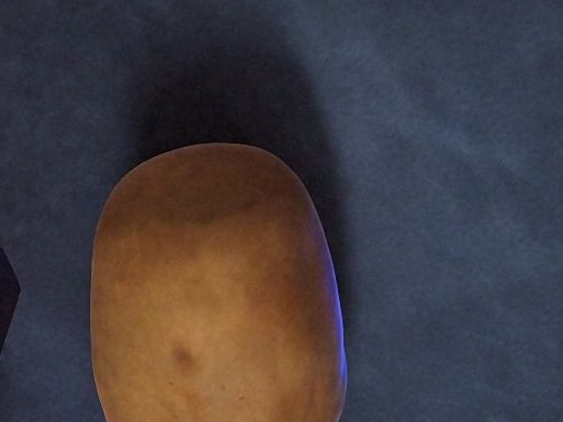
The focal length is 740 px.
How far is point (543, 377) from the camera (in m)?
0.200
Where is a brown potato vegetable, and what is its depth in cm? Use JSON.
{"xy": [185, 373], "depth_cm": 14.5}
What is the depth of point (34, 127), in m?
0.194
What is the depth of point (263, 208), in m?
0.144
